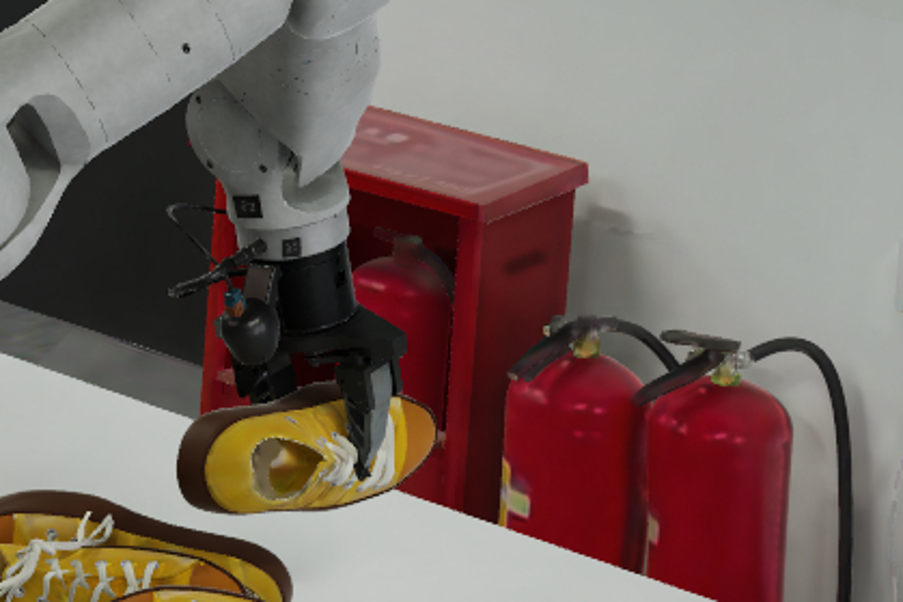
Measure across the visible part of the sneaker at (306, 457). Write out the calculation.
True span ~ 8.6 cm
Endpoints: (303, 386), (310, 511)
Span in pixels = sqrt((310 - 303)**2 + (511 - 386)**2) = 125 px
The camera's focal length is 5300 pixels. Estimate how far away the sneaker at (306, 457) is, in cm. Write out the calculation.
Distance from the camera = focal length * true span / span in pixels = 5300 * 8.6 / 125 = 364.6 cm
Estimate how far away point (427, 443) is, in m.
3.652
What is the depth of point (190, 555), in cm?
364.1
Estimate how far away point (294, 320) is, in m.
3.526
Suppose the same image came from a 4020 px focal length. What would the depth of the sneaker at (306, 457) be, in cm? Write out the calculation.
Distance from the camera = focal length * true span / span in pixels = 4020 * 8.6 / 125 = 276.6 cm
